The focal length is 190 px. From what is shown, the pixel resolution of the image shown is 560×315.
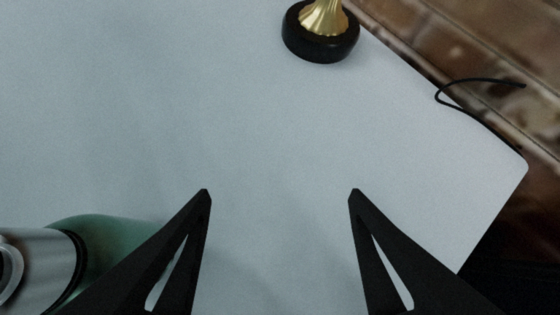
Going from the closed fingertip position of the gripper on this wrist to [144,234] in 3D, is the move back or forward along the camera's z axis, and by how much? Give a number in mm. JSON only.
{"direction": "forward", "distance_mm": 33}

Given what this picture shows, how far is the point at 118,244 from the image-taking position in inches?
4.89

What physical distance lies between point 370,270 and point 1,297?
154 mm

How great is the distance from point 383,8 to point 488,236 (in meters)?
0.542

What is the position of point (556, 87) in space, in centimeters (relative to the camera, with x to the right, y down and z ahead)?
(35.8, -9.1, 24.8)

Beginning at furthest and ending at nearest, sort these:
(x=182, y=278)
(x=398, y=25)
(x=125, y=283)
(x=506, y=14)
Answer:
(x=398, y=25)
(x=506, y=14)
(x=182, y=278)
(x=125, y=283)

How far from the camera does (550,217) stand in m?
0.330

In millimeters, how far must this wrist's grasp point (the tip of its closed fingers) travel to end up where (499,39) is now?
381

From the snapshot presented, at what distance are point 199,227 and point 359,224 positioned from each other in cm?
9.2

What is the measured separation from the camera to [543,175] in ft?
0.999

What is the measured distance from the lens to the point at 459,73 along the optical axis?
12.46 inches

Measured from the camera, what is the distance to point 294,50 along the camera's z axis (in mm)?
320

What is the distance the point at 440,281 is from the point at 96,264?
16.9 cm

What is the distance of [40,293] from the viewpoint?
86 millimetres

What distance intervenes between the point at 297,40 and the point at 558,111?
371 mm

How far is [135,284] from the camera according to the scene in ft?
0.204

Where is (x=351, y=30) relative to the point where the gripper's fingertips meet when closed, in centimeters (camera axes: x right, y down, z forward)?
(11.8, -23.4, 19.6)

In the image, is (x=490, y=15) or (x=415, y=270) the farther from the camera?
(x=490, y=15)

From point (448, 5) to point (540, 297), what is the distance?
452 mm

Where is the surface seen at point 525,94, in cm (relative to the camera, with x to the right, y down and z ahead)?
(34.9, -9.0, 27.2)

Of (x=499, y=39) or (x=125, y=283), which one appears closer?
(x=125, y=283)

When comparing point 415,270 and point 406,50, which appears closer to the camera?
point 415,270

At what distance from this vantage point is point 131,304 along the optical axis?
0.061 metres

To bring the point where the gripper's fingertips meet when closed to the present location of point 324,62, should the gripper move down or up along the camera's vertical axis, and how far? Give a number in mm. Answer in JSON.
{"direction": "up", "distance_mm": 183}

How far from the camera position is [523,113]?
0.284 metres

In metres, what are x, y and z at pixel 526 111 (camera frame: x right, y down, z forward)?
(0.361, -0.068, 0.281)

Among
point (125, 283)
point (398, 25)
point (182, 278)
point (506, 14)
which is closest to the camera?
point (125, 283)
